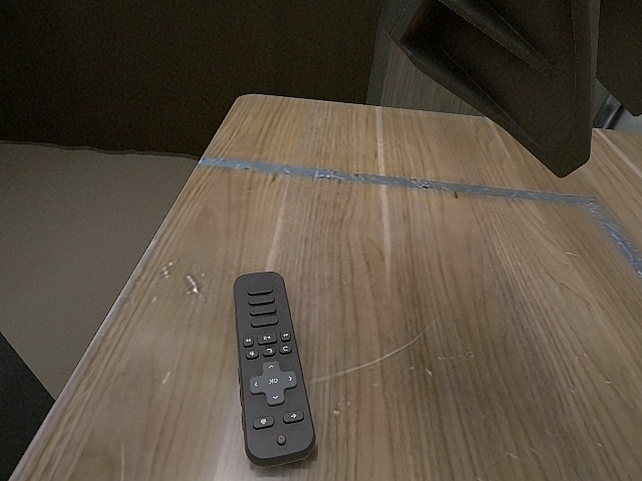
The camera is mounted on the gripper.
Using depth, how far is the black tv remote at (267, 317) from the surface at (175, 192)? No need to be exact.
~174cm.
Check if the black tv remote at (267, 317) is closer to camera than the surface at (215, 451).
No.
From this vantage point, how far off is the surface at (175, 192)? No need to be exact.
~187cm.
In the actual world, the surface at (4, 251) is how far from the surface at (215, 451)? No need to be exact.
~173cm.
